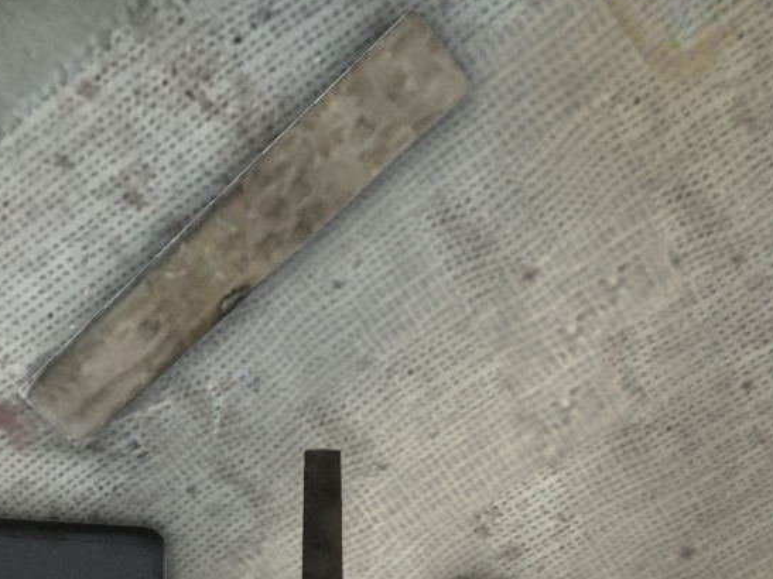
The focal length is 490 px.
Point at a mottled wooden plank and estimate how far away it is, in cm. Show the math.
Position in the image: (256, 215)
Edges: (49, 423), (443, 46)
Size in the image = sqrt((443 - 49)**2 + (423 - 46)**2) = 545 px
Real size ~ 21.8 cm
Distance = focal length * real size / size in the image = 490 * 21.8 / 545 = 19.6 cm
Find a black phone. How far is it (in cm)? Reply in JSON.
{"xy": [41, 566], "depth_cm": 23.0}
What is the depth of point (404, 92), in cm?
18.5
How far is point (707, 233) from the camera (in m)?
0.211
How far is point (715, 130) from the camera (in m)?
0.202
